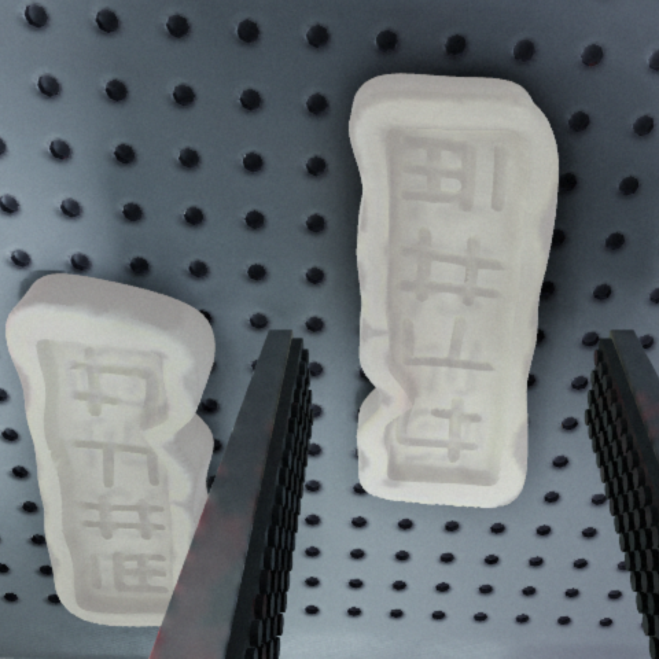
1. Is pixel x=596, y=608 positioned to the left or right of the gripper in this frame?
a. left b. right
b.
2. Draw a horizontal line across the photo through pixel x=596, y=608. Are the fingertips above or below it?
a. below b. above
b.
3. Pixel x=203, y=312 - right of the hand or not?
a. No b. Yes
a.
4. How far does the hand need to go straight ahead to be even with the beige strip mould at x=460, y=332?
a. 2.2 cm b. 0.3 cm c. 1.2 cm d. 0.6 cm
a.
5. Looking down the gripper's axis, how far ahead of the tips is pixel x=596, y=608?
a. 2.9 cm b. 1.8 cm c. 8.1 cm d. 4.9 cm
a.
